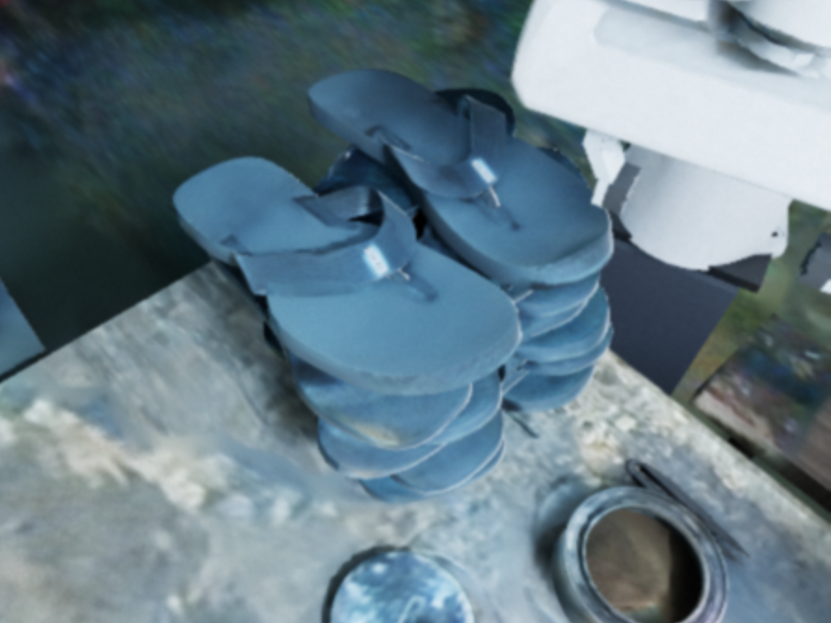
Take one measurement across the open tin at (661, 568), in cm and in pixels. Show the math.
Actual size: about 11.5 cm
Endpoints: (552, 568), (726, 568)
Apparent size = 726 - 552 = 174 px
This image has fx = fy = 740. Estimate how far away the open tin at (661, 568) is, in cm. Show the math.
Distance from the camera = focal length * actual size / apparent size = 740 * 11.5 / 174 = 48.9 cm
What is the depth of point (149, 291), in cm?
154.4
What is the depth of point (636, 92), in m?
0.284
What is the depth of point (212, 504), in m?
0.575
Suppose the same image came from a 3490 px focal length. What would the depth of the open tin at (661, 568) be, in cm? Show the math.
Distance from the camera = focal length * actual size / apparent size = 3490 * 11.5 / 174 = 230.7 cm
